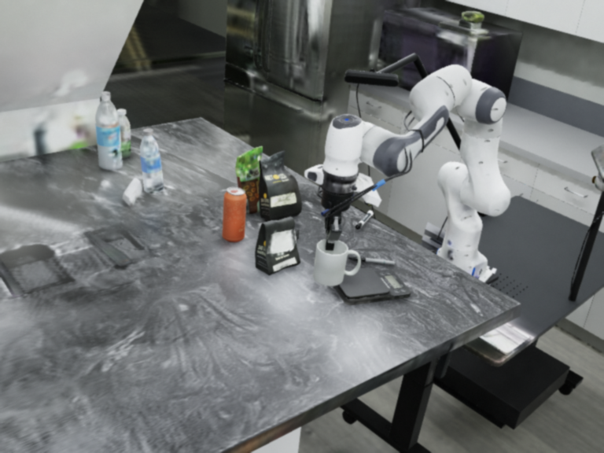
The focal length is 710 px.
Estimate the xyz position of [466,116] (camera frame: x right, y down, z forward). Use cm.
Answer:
(45.5, -30.5, 195.3)

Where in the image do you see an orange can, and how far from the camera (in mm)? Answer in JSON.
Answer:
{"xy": [234, 222], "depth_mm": 2053}

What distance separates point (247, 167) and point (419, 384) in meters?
0.958

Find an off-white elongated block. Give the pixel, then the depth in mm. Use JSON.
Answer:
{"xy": [133, 190], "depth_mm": 2274}

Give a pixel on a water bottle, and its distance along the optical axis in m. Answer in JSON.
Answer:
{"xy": [149, 154], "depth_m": 2.272}

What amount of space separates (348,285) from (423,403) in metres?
0.816

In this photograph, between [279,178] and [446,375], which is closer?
[279,178]

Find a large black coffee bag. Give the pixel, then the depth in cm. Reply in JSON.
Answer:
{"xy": [274, 181], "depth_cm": 220.7}

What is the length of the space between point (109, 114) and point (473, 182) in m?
1.210

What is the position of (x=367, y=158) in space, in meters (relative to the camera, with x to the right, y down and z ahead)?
(0.160, -0.166, 1.728)

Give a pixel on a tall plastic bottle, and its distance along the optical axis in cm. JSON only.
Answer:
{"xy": [110, 138], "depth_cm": 240.4}

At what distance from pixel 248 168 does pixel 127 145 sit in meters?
0.574

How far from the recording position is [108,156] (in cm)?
243.4

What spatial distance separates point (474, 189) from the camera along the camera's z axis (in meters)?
2.116

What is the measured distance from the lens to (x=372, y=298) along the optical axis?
1.866 m

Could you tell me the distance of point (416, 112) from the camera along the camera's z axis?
183.1cm

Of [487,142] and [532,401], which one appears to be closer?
[487,142]

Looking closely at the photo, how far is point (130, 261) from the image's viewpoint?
1952 millimetres

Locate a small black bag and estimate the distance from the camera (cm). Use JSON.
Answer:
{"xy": [283, 243], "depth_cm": 196.3}

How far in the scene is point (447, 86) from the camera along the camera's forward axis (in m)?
1.827

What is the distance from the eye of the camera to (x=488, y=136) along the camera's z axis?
2042 mm

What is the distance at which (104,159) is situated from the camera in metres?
2.442

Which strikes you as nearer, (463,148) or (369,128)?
(369,128)
